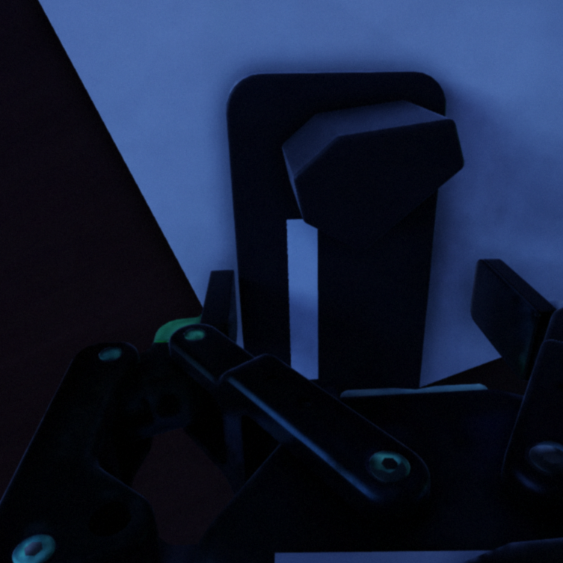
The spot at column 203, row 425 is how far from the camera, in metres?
0.122 metres

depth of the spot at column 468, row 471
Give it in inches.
3.2 inches

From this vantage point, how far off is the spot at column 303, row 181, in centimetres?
10.8 centimetres

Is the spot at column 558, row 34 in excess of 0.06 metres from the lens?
yes

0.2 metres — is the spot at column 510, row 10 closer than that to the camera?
yes

